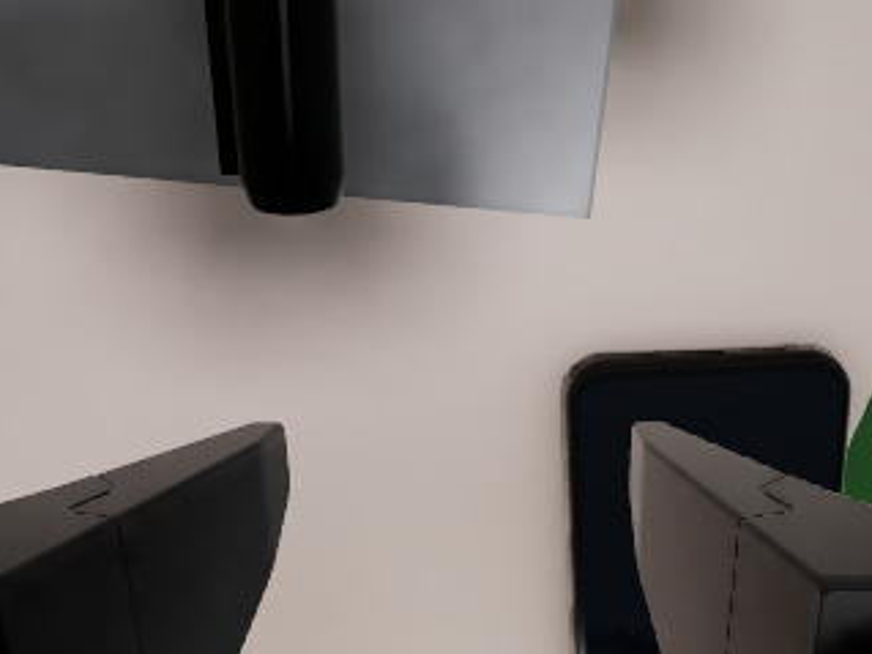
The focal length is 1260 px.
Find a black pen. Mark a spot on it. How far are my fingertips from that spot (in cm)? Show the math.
Where the fingertips would meet: at (459, 447), depth ~ 16.6 cm
Black pen: at (269, 56), depth ~ 11.7 cm
Ahead = object depth - fingertip depth = 11.7 - 16.6 = -4.9 cm
Right of the fingertips ~ -1.5 cm
Down from the fingertips ~ -3.8 cm
Distance = sqrt(ahead**2 + right**2 + down**2) = sqrt((-4.9)**2 + (-1.5)**2 + (-3.8)**2) = 6.4 cm
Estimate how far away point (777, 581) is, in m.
0.101
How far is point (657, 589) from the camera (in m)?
0.146
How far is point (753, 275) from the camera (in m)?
0.316
